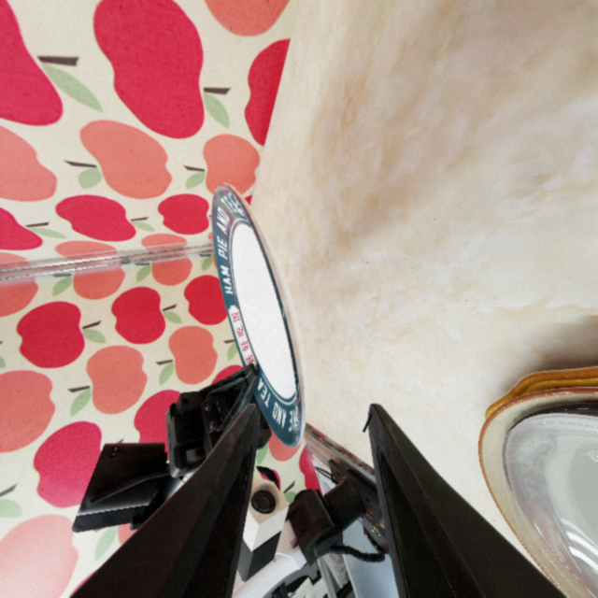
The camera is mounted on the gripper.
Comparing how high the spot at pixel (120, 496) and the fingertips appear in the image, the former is lower.
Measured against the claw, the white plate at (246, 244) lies left.
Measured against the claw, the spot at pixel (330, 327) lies right.
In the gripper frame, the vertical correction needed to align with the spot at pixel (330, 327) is 14.6 cm down.
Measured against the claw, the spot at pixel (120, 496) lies left.
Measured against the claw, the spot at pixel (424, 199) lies right.
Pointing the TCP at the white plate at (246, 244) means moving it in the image up.
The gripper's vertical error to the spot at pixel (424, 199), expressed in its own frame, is 8.1 cm up.
